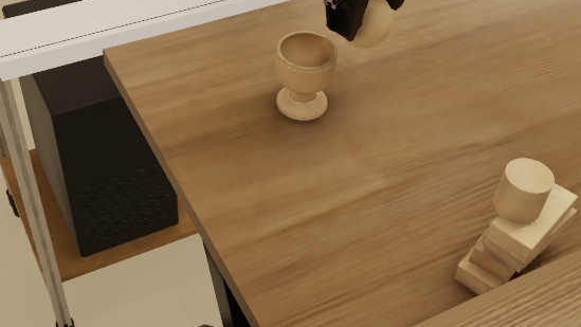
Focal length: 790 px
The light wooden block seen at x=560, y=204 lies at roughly 20.0 inches from the camera.
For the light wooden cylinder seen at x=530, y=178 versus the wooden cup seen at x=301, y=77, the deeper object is the wooden cup.
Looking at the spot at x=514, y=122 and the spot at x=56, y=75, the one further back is the spot at x=56, y=75.
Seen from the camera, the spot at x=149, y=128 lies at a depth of 24.1 inches.
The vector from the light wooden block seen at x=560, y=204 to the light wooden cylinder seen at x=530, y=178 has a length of 1.6 inches.
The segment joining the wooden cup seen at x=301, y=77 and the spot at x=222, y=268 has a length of 6.1 inches.
